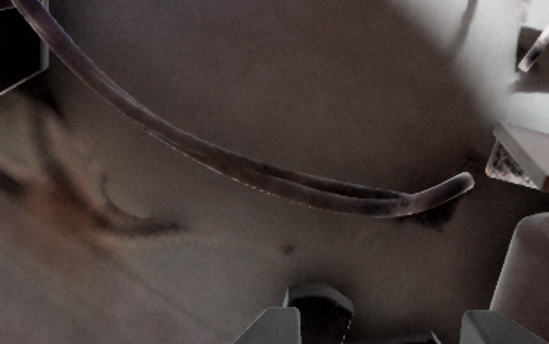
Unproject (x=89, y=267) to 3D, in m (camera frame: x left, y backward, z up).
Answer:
(0.035, -0.165, -0.018)

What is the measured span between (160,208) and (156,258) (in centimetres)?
1.1

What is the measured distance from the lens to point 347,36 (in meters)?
0.154

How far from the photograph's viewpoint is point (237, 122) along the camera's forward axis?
0.523 feet

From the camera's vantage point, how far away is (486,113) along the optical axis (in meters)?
0.159

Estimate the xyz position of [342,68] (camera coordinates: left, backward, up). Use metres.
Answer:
(-0.012, -0.156, 0.019)

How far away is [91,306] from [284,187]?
52 millimetres

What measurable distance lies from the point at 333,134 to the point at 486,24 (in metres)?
0.034

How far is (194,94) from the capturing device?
0.517 ft

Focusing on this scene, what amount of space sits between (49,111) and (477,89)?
7.8 centimetres

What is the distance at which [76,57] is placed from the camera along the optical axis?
0.129 meters

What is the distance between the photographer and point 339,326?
166 millimetres

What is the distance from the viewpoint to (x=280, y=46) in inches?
6.09

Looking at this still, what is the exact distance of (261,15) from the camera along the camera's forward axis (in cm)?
15.3

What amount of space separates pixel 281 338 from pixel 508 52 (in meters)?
0.083

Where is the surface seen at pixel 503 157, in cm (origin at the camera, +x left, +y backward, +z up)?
(-4.3, -15.7, 0.3)

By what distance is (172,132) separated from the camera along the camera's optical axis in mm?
127
